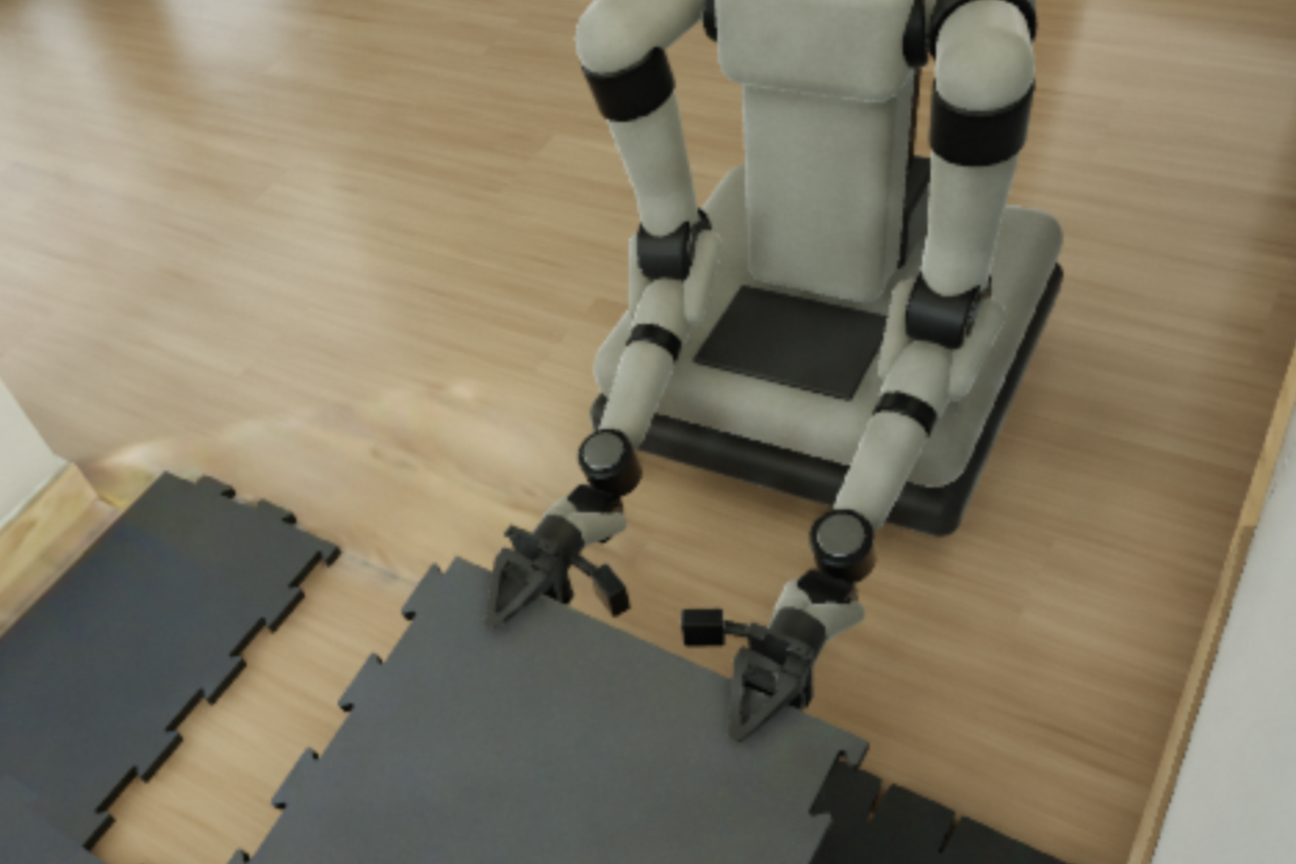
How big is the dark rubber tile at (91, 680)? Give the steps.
Actual size ≈ 45.7 cm
Edges: (11, 776), (242, 504)
Size in the image = √((242 - 11)² + (776 - 504)²) = 357 px
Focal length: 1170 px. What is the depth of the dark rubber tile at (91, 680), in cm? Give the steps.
Depth = focal length × actual size / size in the image = 1170 × 45.7 / 357 = 149.8 cm
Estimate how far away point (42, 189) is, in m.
2.334
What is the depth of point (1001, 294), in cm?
141.7
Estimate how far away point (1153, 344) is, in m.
1.583
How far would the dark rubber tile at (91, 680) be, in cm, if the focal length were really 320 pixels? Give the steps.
Depth = focal length × actual size / size in the image = 320 × 45.7 / 357 = 41.0 cm
